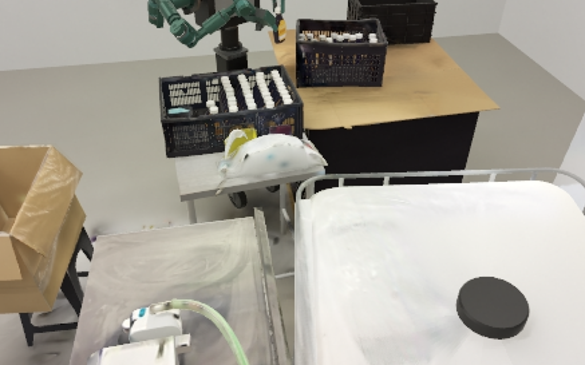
the black crate at 204,143/the open cardboard box at 31,226 farther from lens: the black crate
the white plastic bag at 281,146 range from camera: 2.1 m
point 408,290 distance from viewpoint: 1.3 m
